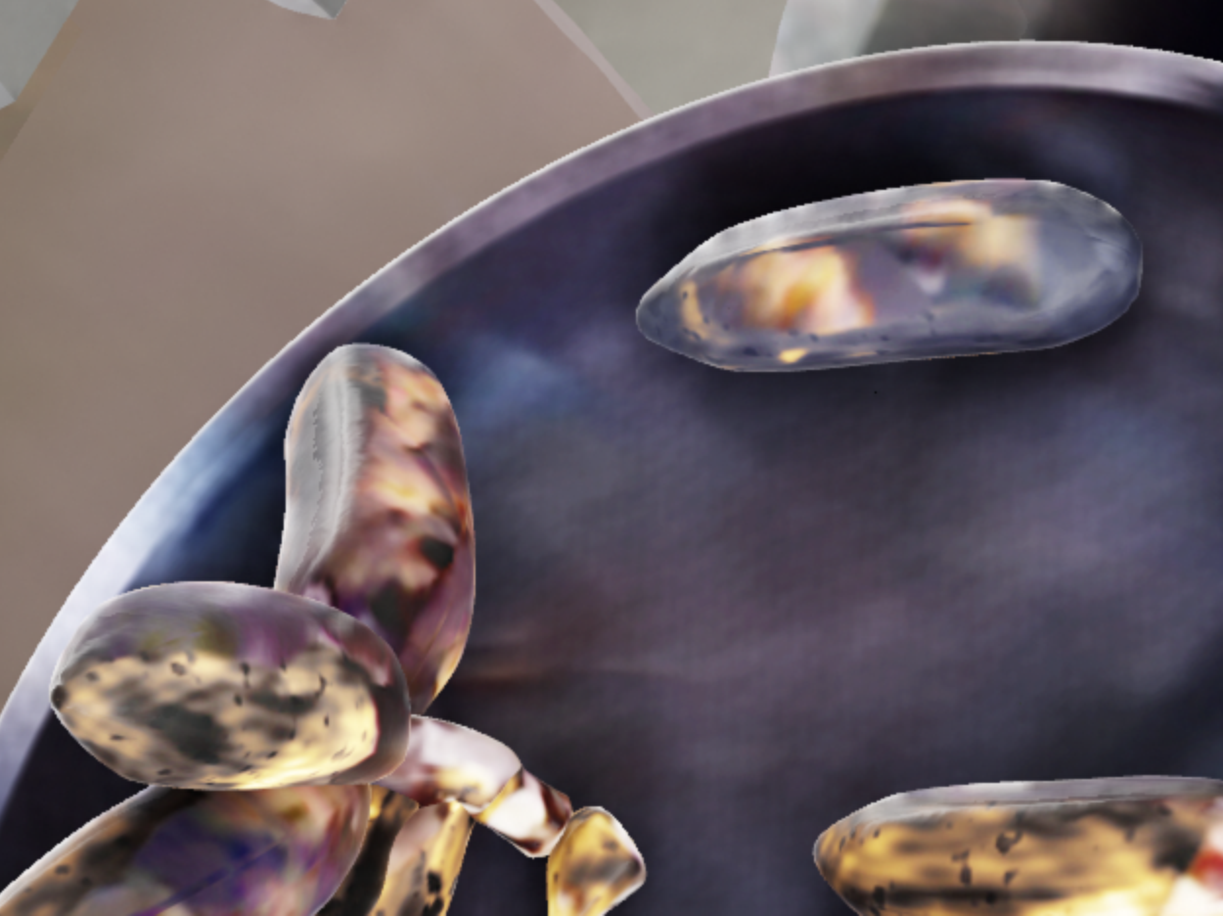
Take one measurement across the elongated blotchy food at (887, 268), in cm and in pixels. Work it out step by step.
Actual span ≈ 2.7 cm
Edges: (881, 190), (896, 362)
Span in the image = √((896 − 881)² + (362 − 190)²) = 173 px
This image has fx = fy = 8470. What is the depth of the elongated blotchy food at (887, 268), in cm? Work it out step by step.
Distance = focal length × actual span / span in the image = 8470 × 2.7 / 173 = 132.2 cm
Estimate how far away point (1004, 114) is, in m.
1.342
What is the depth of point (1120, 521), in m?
1.296
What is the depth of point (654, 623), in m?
1.326
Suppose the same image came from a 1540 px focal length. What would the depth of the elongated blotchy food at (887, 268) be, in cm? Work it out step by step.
Distance = focal length × actual span / span in the image = 1540 × 2.7 / 173 = 24.0 cm
